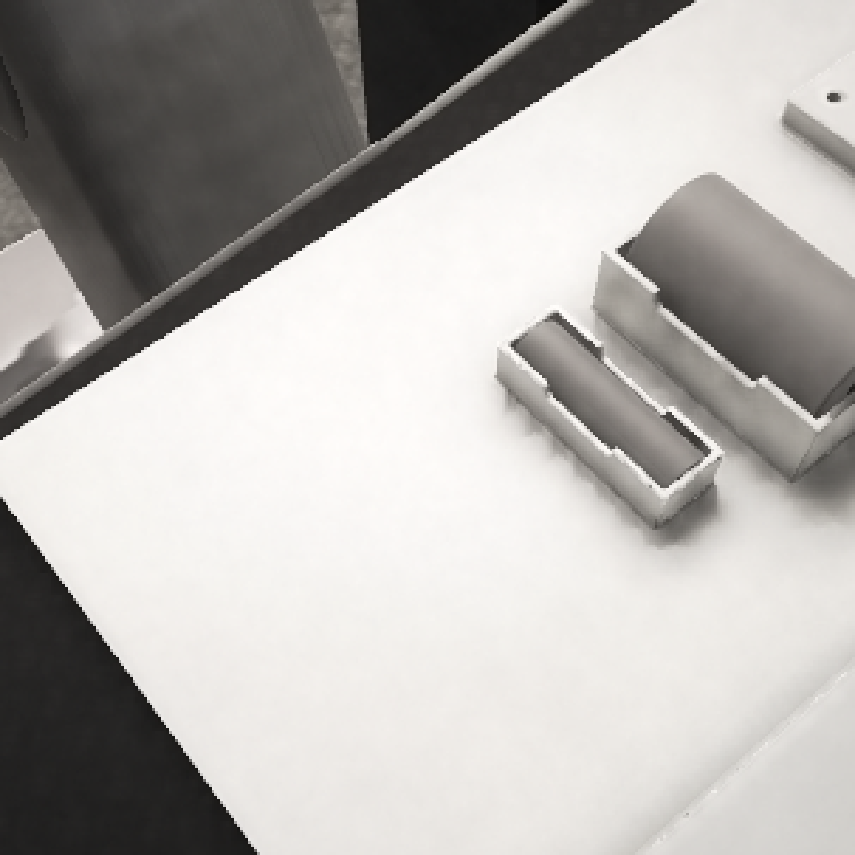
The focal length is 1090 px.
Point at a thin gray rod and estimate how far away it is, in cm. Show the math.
Position in the image: (568, 368)
Edge pixels: (527, 335), (684, 476)
Size in pixels = √((684 − 527)² + (476 − 335)²) = 211 px
Physical size ≈ 4.9 cm
Depth = focal length × physical size ÷ size in pixels = 1090 × 4.9 ÷ 211 = 25.3 cm
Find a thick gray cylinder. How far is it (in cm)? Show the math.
Position in the image: (816, 314)
Edge pixels: (722, 356), (809, 243)
Size in pixels = √((809 − 722)² + (356 − 243)²) = 143 px
Physical size ≈ 3.0 cm
Depth = focal length × physical size ÷ size in pixels = 1090 × 3.0 ÷ 143 = 22.9 cm
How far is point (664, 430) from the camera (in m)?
0.240
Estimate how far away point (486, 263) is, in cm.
28.2
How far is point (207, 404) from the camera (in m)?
0.266
